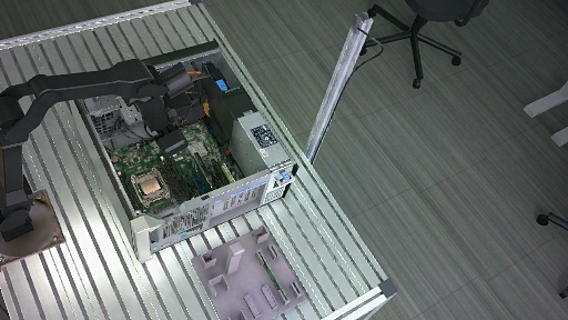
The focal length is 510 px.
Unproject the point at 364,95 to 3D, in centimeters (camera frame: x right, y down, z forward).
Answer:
(43.8, -35.4, 275.5)

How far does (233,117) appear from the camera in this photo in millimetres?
1286

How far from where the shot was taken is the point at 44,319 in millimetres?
1111

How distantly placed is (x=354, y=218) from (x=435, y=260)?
40.4cm

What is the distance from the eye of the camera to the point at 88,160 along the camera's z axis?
1.333m

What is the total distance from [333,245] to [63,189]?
703mm

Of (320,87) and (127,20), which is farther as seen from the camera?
(320,87)

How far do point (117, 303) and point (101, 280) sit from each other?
2.68 inches

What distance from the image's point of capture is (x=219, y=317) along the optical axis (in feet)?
3.842

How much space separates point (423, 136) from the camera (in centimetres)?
266.8

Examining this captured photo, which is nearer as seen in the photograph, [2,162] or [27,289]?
[2,162]

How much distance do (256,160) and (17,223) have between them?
1.839ft

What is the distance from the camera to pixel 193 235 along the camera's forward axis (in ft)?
4.144

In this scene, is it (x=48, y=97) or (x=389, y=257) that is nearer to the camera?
(x=48, y=97)

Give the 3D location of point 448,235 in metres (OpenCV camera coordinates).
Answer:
(0.768, 0.349, 2.356)

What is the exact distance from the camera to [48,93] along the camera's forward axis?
901 mm

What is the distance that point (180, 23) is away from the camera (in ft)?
5.499
